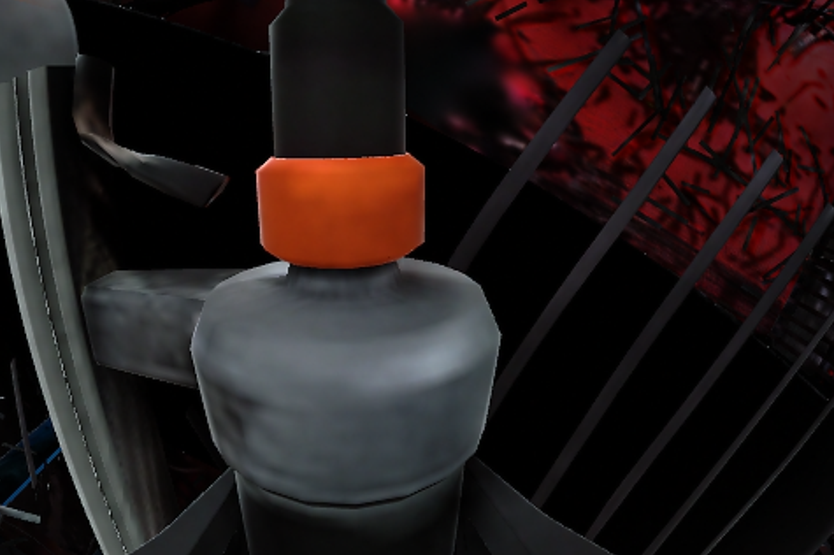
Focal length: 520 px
Figure out whether the dark grey strip at pixel 722,237 lies left or right of the hand.
Answer:
right
Looking down the gripper's axis, how far ahead of the tips is the dark grey strip at pixel 722,237 (cm)? Roughly is fine. Digits only.
Answer:
8
Looking through the wrist camera, do I go up or down to face the dark grey strip at pixel 722,237 head-on?
Answer:
up
